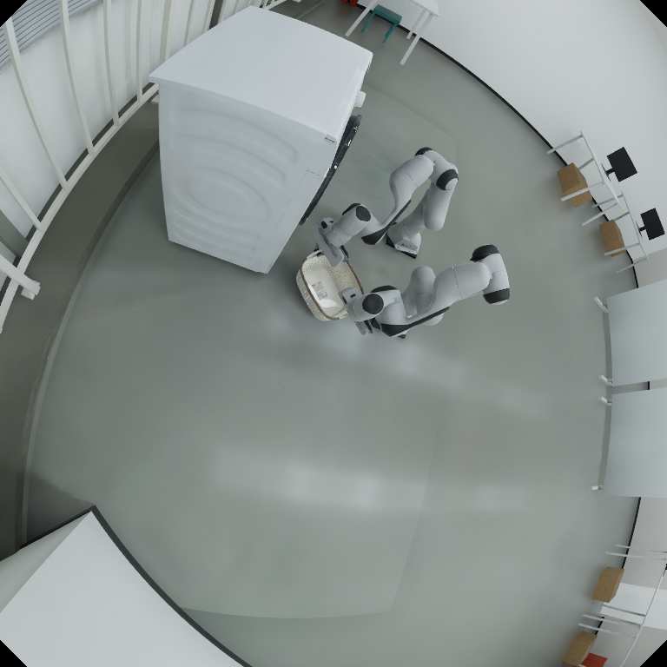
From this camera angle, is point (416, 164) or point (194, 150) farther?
point (416, 164)

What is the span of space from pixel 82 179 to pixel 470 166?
111.04 inches

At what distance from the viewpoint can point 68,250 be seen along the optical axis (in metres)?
0.950

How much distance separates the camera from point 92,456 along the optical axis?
923 mm

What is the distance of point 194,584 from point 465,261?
7.887 ft

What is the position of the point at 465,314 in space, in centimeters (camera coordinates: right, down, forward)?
(83.7, -11.8, 184.9)

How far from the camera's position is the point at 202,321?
4.020 feet

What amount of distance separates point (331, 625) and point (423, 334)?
169.4cm

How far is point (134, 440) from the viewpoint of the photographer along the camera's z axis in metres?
1.015

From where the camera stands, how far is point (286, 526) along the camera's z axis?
1182mm

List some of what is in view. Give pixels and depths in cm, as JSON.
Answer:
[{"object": "white washing machine", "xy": [238, 153], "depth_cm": 68.4}]

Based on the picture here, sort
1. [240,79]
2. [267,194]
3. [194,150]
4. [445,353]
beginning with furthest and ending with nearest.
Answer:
1. [445,353]
2. [267,194]
3. [194,150]
4. [240,79]

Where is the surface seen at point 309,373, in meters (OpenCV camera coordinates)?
(-0.106, 0.175, 1.371)

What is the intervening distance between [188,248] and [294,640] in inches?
79.01

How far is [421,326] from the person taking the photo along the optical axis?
1.678 metres

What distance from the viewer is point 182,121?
584mm

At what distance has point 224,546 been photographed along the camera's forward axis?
1.057 meters

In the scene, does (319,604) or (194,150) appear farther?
(319,604)
